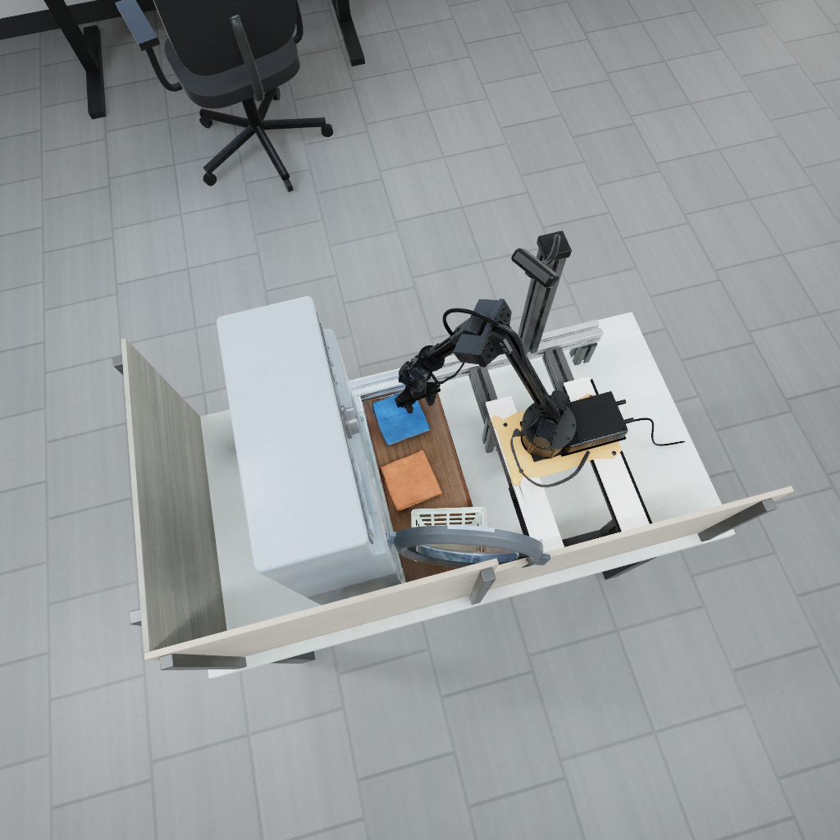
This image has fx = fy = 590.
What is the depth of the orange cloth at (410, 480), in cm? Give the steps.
Actual span ~ 10.1 cm
Edge pixels: (388, 490), (432, 471)
Apparent span = sqrt((432 - 388)**2 + (490 - 471)**2) = 48 px
Depth = focal length * actual span / apparent span = 590 * 10.1 / 48 = 124.1 cm
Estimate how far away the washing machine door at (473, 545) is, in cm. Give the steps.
Actual span ~ 23.3 cm
Edge pixels: (394, 545), (542, 545)
Apparent span = 542 - 394 = 148 px
Depth = focal length * actual span / apparent span = 590 * 23.3 / 148 = 92.9 cm
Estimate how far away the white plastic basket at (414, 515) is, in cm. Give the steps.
Actual span ~ 14.8 cm
Edge pixels: (411, 517), (486, 517)
Apparent span = 486 - 411 = 75 px
Depth = focal length * actual span / apparent span = 590 * 14.8 / 75 = 116.4 cm
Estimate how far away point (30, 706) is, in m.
1.905
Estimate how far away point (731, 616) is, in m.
1.951
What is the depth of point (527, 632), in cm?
194.9
